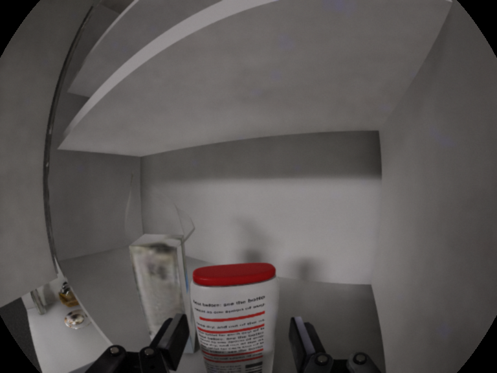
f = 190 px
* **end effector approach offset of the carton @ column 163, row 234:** 1.7 cm
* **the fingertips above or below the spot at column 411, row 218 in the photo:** below
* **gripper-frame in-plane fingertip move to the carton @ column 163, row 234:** left: 5.6 cm and up: 6.0 cm
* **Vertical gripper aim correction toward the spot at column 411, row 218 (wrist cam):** up
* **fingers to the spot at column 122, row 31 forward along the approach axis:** 5.4 cm
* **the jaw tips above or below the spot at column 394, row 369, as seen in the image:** above
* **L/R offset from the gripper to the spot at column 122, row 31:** left: 16.8 cm
